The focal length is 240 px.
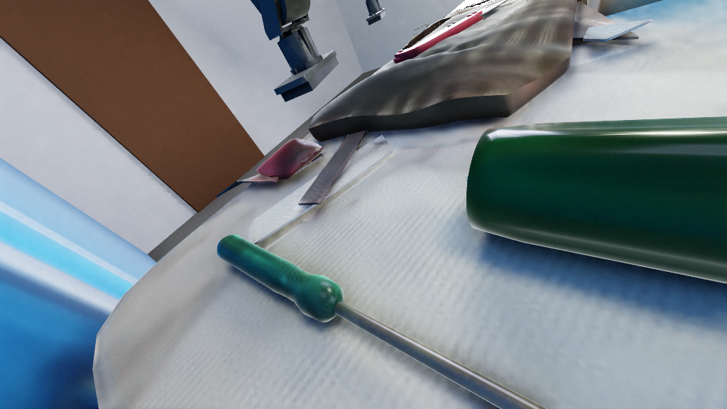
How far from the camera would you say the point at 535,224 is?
40mm

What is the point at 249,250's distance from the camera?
0.073m

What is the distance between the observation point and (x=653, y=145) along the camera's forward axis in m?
0.031

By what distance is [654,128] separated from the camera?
3.2 cm

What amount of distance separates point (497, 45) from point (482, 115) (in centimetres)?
5.2

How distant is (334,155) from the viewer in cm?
11.7

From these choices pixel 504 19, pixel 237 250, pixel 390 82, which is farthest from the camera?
pixel 504 19

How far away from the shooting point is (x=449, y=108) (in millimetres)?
94

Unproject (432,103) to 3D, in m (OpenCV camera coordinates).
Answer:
(0.028, -0.041, 0.097)

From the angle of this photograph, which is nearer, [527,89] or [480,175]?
[480,175]

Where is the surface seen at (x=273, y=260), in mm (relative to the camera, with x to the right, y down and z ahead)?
(-24, 15, 65)

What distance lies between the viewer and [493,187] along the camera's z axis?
4.2 centimetres

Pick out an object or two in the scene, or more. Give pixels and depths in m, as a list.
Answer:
- brown black checked cloth [528,47]: 0.106 m
- dark brown strip [345,148]: 0.118 m
- small green screwdriver [304,294]: 0.052 m
- pale blue shard [610,30]: 0.098 m
- red thread snips [452,30]: 0.173 m
- large green screwdriver [551,192]: 0.037 m

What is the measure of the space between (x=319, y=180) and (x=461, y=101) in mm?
63

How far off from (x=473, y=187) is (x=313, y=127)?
11.1 centimetres

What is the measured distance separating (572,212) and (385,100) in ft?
0.327

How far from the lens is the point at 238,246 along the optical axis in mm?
76

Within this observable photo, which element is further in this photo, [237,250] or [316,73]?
[316,73]
